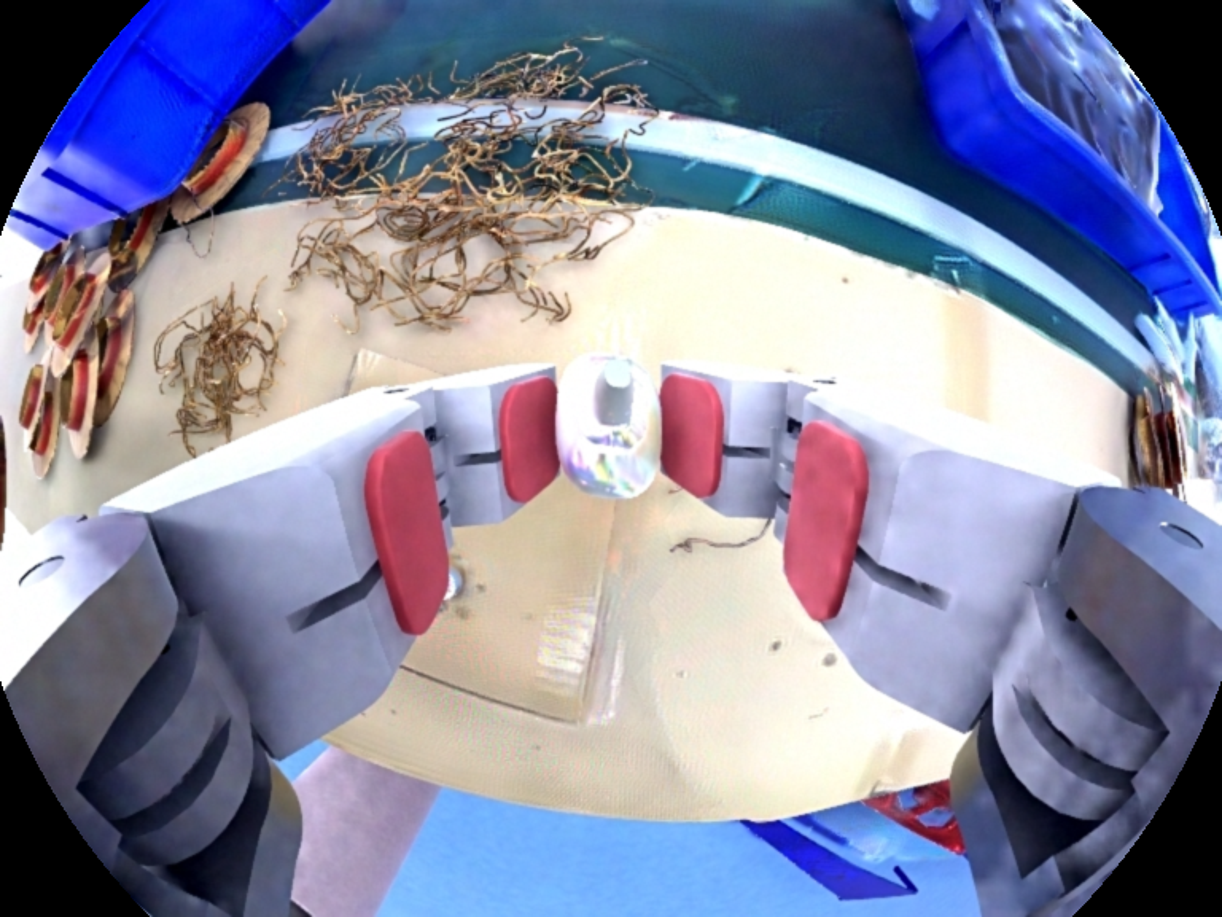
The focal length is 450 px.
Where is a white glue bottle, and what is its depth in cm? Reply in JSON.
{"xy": [616, 387], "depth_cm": 6.4}
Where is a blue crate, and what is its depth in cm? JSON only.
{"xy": [977, 134], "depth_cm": 22.7}
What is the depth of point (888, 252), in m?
0.238
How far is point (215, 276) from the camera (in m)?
0.227
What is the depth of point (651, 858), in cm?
97.0
